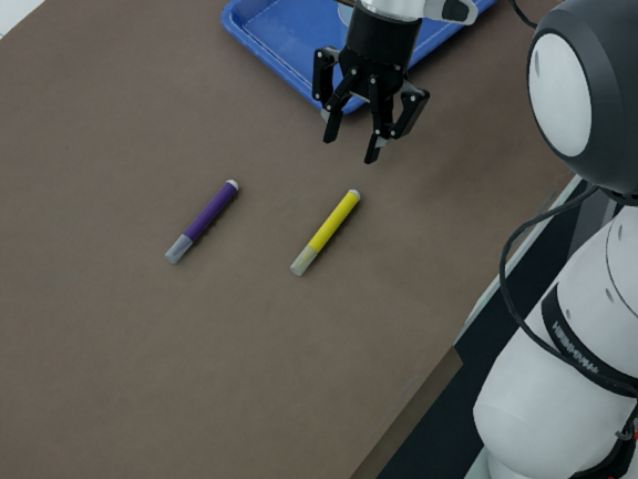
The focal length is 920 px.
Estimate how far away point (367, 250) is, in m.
1.097
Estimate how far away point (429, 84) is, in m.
1.213
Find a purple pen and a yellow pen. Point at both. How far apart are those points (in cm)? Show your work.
Purple pen: pixel (223, 197), depth: about 113.4 cm
Yellow pen: pixel (335, 218), depth: about 110.3 cm
Offset in the image plane: about 14.1 cm
Depth offset = 113.4 - 110.3 = 3.1 cm
Total distance = sqrt(offset in the image plane^2 + depth offset^2) = sqrt(14.1^2 + 3.1^2) = 14.4 cm
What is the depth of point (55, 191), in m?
1.181
